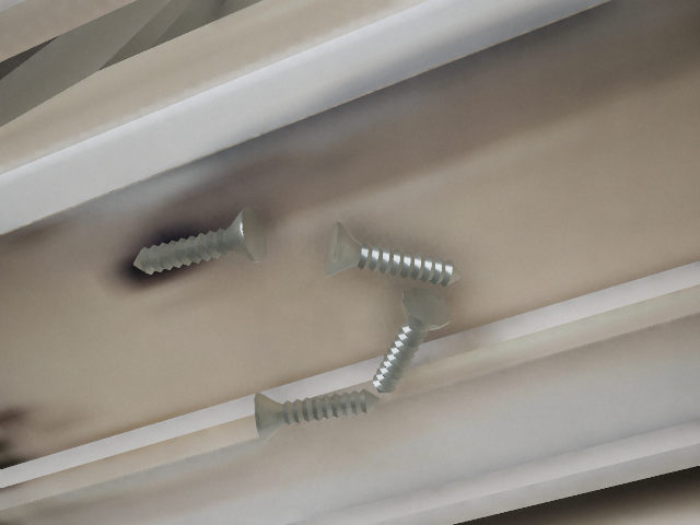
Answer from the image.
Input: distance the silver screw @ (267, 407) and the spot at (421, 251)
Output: 1.3 inches
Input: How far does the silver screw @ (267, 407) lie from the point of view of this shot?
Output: 4.7 inches
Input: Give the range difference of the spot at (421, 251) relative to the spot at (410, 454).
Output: -0.8 inches
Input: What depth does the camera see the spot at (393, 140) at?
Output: 4.1 inches
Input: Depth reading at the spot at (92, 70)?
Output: 6.0 inches
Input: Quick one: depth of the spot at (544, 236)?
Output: 4.3 inches
